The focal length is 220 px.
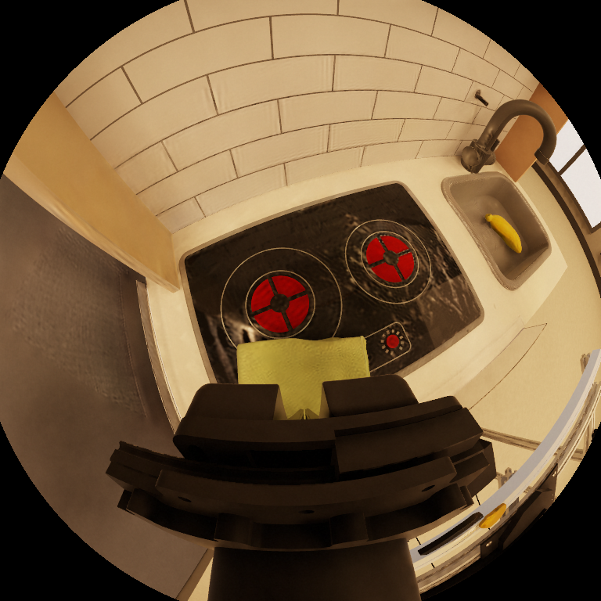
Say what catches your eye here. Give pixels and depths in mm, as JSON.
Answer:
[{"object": "yellow banana", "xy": [499, 223], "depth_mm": 277}]

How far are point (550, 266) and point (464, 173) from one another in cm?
22.3

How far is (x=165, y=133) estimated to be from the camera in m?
0.115

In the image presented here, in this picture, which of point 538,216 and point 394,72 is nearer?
point 394,72

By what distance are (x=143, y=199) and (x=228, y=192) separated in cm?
8.9

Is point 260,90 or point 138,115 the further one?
point 260,90

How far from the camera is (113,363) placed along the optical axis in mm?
215

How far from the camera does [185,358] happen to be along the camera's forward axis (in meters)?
0.184

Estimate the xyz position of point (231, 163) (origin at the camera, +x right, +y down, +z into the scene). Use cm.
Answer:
(-6.5, -12.8, 17.5)

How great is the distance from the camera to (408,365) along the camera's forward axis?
0.569 feet

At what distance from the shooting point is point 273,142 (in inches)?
6.67

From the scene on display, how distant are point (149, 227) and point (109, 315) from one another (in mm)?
179

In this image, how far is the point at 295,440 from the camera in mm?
32

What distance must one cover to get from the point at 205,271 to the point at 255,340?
0.274ft

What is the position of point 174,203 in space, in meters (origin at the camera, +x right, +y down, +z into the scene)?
(-0.127, -0.098, 0.184)

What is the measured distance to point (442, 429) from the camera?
3.1 centimetres

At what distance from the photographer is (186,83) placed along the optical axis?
85 millimetres

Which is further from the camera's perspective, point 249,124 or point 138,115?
point 249,124
